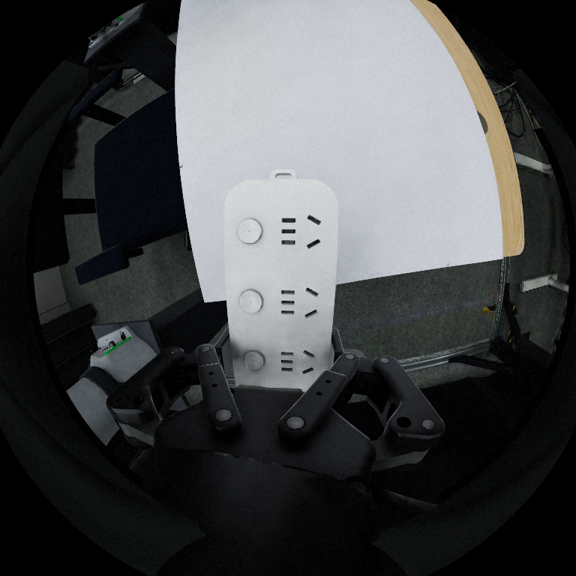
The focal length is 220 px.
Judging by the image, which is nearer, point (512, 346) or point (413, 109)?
point (413, 109)

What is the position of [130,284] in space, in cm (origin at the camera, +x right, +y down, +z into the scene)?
(-98.2, -2.1, 112.9)

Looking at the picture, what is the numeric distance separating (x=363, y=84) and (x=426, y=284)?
946 millimetres

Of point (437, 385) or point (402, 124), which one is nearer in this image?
point (402, 124)

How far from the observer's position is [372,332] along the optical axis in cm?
101.6

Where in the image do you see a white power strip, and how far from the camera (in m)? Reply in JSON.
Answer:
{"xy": [268, 350], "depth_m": 0.141}

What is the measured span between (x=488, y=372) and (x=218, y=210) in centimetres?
177.9

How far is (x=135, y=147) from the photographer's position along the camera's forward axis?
47.5 centimetres

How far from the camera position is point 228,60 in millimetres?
213

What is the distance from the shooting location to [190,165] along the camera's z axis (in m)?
0.27

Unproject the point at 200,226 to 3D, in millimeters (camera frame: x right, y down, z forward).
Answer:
(-126, -89, 293)

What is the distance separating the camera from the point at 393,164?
0.24 m

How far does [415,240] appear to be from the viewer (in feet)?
0.86

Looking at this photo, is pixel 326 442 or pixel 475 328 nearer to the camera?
pixel 326 442

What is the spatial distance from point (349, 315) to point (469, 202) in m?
0.81

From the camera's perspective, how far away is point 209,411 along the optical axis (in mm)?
68

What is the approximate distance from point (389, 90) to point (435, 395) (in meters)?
1.36

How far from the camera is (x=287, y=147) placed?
252 millimetres
